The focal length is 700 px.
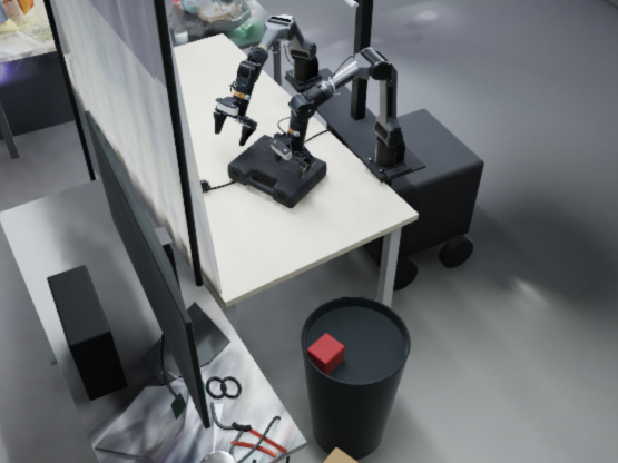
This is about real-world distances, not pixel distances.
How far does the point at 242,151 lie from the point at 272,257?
0.530m

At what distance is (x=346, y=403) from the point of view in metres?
2.144

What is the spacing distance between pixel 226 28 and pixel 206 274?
1676 millimetres

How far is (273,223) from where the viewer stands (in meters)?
2.233

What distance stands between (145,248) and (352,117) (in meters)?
1.334

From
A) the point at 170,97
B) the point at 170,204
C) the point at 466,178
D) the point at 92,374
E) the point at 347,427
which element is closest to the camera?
the point at 170,97

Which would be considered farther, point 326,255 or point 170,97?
point 326,255

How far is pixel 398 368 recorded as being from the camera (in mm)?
2093

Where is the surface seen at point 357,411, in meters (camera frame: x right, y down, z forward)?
(0.152, 0.559, 2.177)

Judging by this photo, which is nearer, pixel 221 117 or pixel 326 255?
pixel 326 255

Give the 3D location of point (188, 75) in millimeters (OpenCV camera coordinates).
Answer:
(-489, -636, 2844)

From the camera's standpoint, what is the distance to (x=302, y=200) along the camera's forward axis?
90.87 inches

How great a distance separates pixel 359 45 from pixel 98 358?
4.460ft

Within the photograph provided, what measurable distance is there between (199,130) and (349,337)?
3.127 ft

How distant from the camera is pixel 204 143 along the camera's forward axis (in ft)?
8.287

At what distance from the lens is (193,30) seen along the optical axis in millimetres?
3292

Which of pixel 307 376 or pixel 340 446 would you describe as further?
pixel 340 446

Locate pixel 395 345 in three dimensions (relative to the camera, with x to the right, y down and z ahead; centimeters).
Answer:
(27.3, 35.9, 220.2)

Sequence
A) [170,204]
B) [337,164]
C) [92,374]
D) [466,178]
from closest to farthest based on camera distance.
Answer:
1. [92,374]
2. [170,204]
3. [337,164]
4. [466,178]

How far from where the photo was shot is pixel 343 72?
2056 millimetres

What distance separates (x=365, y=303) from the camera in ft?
7.532

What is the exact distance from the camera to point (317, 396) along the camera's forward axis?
2.213 metres

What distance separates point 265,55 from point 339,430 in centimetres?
124.7
